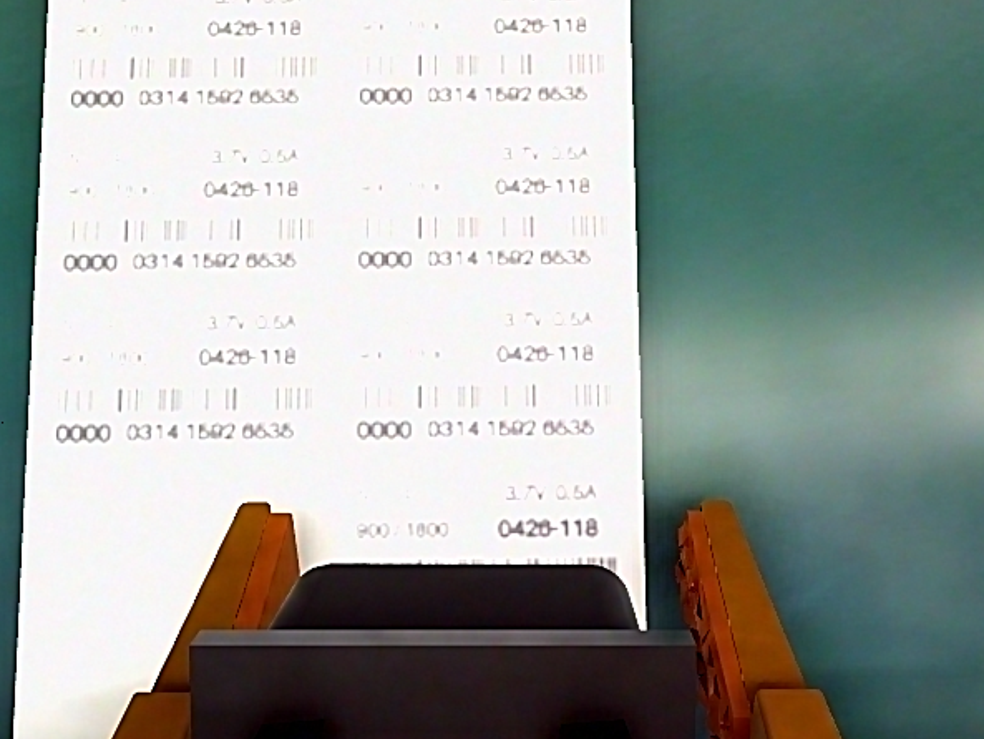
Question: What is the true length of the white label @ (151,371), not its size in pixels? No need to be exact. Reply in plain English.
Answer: around 2 in

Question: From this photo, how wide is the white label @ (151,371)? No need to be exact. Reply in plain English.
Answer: I'd put it at 1 in.

